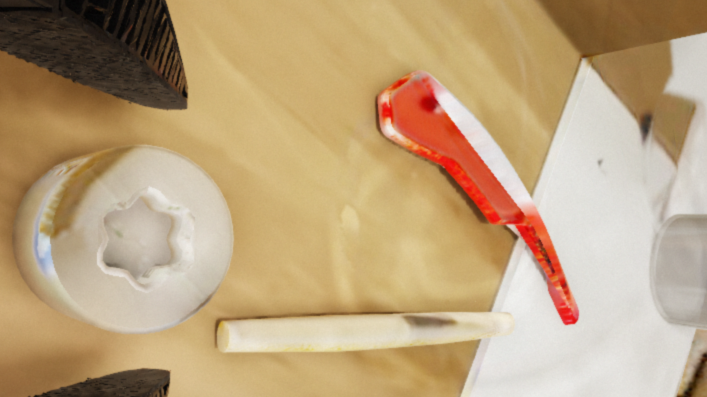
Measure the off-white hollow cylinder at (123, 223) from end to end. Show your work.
Actual size ≈ 5.4 cm
Edges: (123, 146), (123, 334)
Size in the image = 334 - 146 = 188 px
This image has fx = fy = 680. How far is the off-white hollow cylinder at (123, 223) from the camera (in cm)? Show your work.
Distance = focal length * actual size / size in the image = 680 * 5.4 / 188 = 19.5 cm
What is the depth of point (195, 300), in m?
0.209
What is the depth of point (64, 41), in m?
0.134
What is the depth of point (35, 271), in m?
0.192
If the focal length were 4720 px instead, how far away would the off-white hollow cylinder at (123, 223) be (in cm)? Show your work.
Distance = focal length * actual size / size in the image = 4720 * 5.4 / 188 = 135.6 cm
